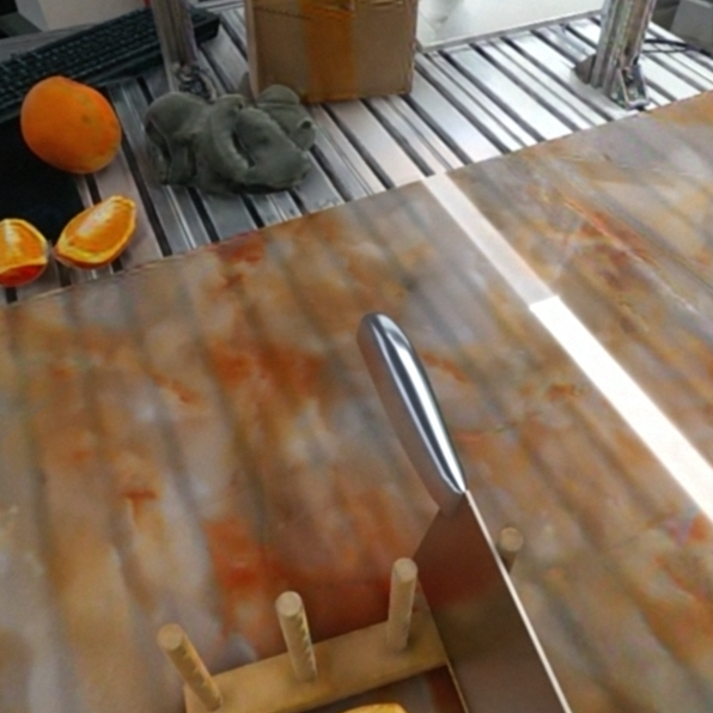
### Determine whether the kitchen knife at (458, 584) or the spot at (519, 316) is closer to the camera. Answer in a sentence.
The kitchen knife at (458, 584) is the nearer one.

### Determine whether the wooden rack at (419, 652) or the gray cloth at (278, 147) is closer to the camera. Answer in a sentence.
The wooden rack is the nearer one.

### Determine whether the spot at (392, 60) or the spot at (410, 250) is closer to the camera. Answer in a sentence.
The spot at (410, 250) is the nearer one.

